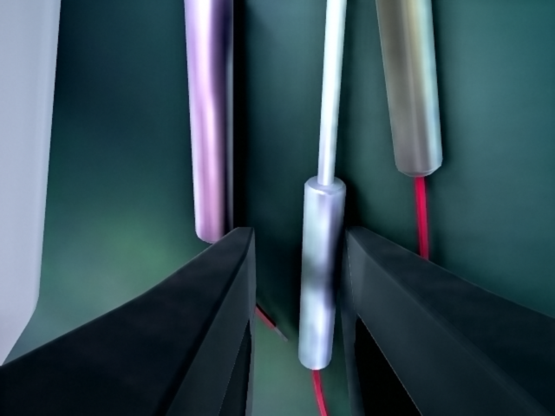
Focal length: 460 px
<question>dist pixel [102, 97] to pixel [290, 318]? [millimeters] Leave out the unit.</question>
<answer>50</answer>
<question>depth of the cylindrical component seen at [328, 219]
[millimeters] Leave out the unit.</question>
<answer>65</answer>
<question>From where this photo was taken, how far away is pixel [290, 318]? [millimeters] Leave out the unit.</question>
<answer>84</answer>
<question>Estimate how far from the lens pixel [102, 97] is. [millimeters] Leave out the unit.</question>
<answer>70</answer>
<question>how far away is the cylindrical component seen at [328, 219] from pixel [280, 177]
[millimeters] Leave out the unit.</question>
<answer>11</answer>
<question>From the camera, how far is pixel [115, 405]? [millimeters] Leave out the unit.</question>
<answer>22</answer>
<question>depth of pixel [536, 162]
[millimeters] Leave out the unit.</question>
<answer>61</answer>
<question>What is the depth value of pixel [280, 177]? [millimeters] Leave out the unit.</question>
<answer>70</answer>
